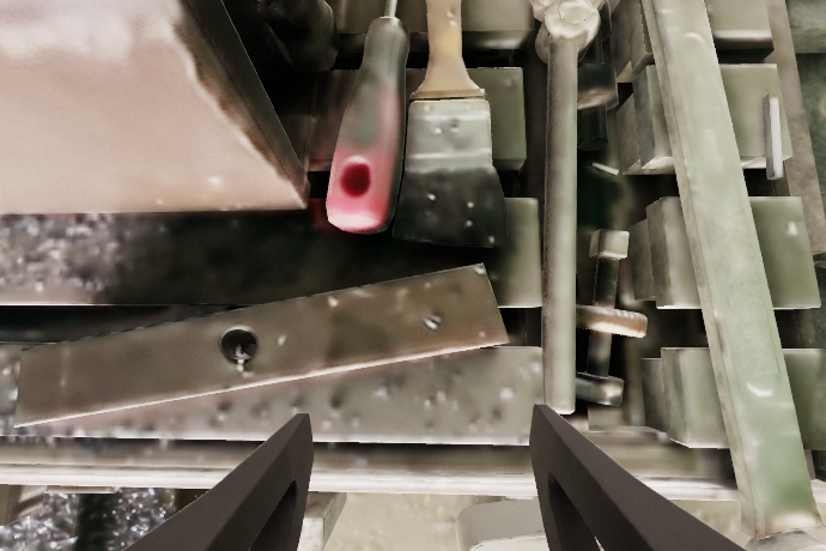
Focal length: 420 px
How long is it, the metal bar at (448, 304)?
A: 27.1 centimeters
B: 41.0 centimeters
C: 17.9 centimeters
Answer:
C: 17.9 centimeters
narrower than 1.2 centimeters, the metal bar at (448, 304)?
A: No
B: Yes
Answer:
A: No
